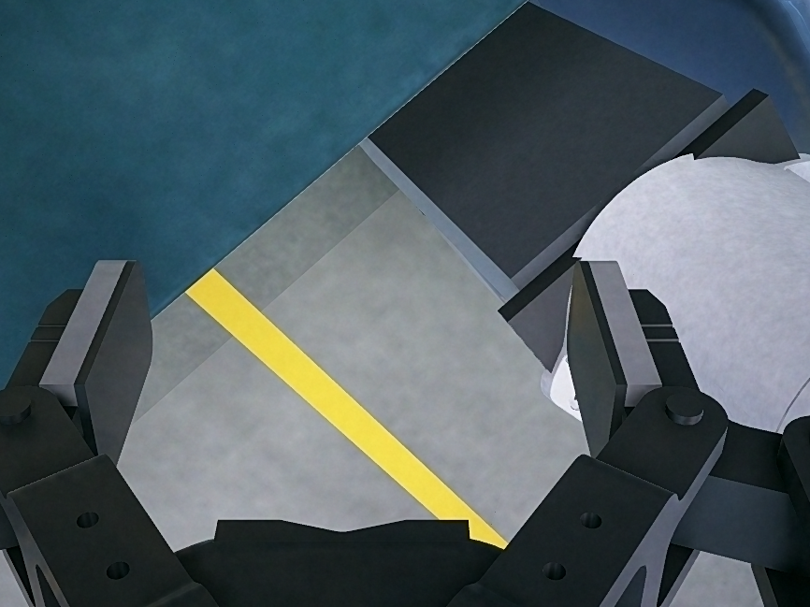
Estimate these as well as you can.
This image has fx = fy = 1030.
Within 22 mm, is the end effector aimed at point (x=451, y=21)? Reply YES or NO.
NO
How far apart are the fingertips and point (x=240, y=144)? Answer in a sentence.
That's about 252 mm.
Does point (x=802, y=239) lie left or right of the jaws? Tell me briefly.
right
